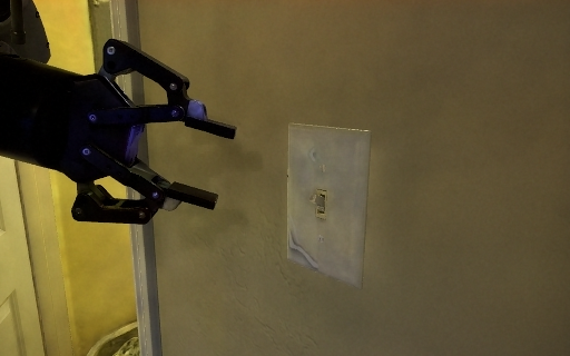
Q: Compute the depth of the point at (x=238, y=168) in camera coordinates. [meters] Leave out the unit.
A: 0.399
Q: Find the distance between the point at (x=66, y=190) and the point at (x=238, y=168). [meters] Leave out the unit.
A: 1.202
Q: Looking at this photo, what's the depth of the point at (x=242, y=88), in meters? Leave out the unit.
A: 0.376
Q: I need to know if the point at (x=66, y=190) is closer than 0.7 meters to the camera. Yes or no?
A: no
